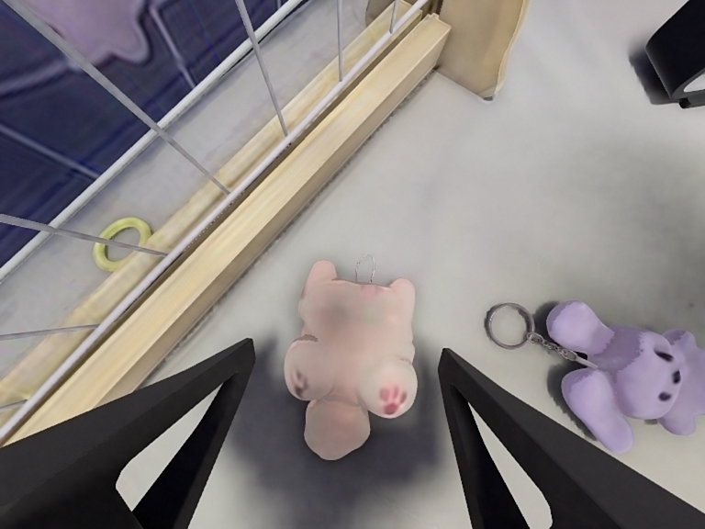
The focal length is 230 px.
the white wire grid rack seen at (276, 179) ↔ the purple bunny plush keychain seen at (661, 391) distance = 23.7 centimeters
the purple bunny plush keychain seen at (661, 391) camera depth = 11.8 centimeters
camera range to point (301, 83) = 20.0 centimeters
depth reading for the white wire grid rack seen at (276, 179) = 14.5 centimeters
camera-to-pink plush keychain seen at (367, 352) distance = 12.1 centimeters
